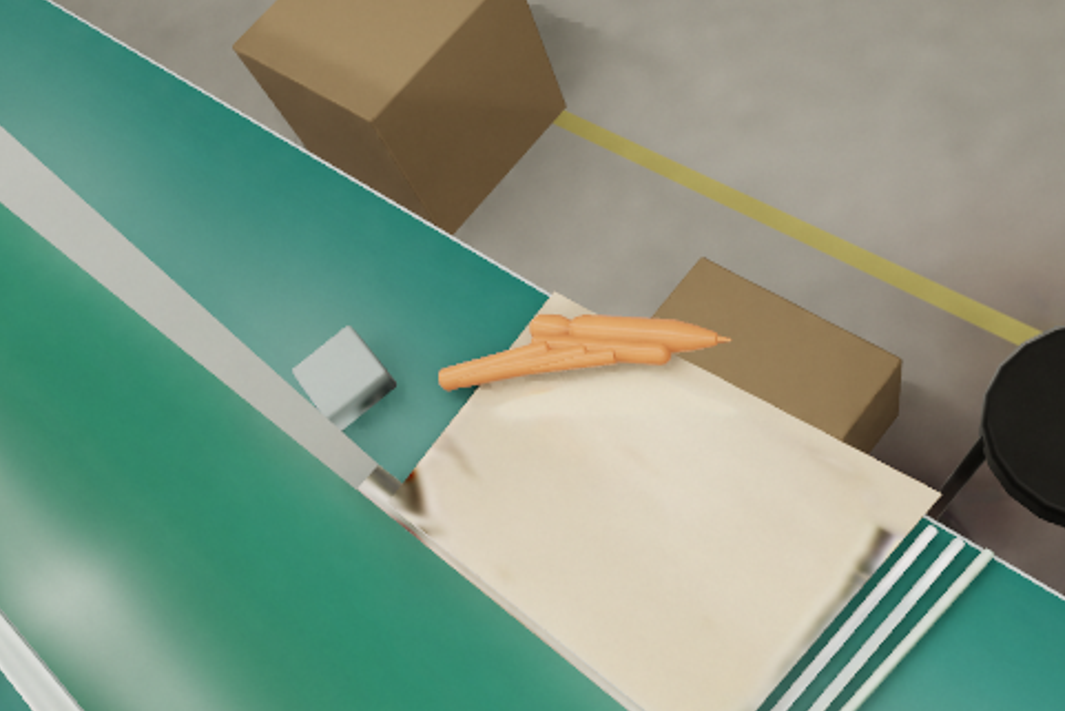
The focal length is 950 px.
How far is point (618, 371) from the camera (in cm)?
111.6
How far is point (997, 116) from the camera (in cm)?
203.9
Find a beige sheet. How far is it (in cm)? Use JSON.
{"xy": [700, 477], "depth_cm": 103.4}
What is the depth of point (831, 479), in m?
0.996
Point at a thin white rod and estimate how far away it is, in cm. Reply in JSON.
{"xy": [977, 565], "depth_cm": 91.6}
